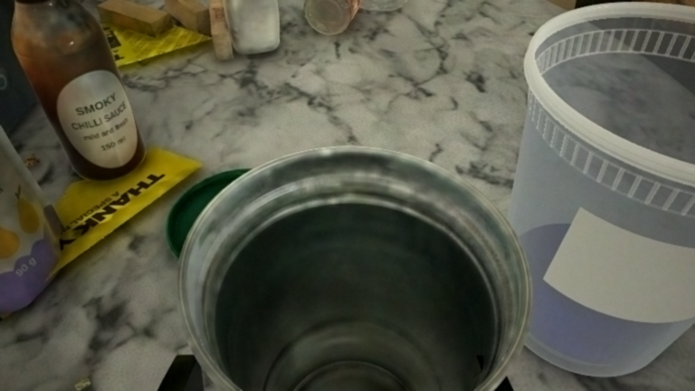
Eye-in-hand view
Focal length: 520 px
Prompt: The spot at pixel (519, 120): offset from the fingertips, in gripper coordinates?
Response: You'd move 13.5 centimeters right, 3.7 centimeters up and 24.3 centimeters forward.

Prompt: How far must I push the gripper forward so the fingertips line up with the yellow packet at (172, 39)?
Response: Roughly 34.9 centimeters ahead of the tips.

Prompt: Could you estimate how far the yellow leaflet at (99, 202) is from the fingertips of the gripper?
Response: It's 22.3 centimeters.

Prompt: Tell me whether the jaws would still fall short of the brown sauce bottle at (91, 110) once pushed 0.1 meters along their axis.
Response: yes

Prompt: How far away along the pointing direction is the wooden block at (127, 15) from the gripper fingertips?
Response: It's 36.4 centimeters.

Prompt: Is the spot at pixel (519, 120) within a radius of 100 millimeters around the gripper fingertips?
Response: no

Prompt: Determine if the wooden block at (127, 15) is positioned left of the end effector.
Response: yes

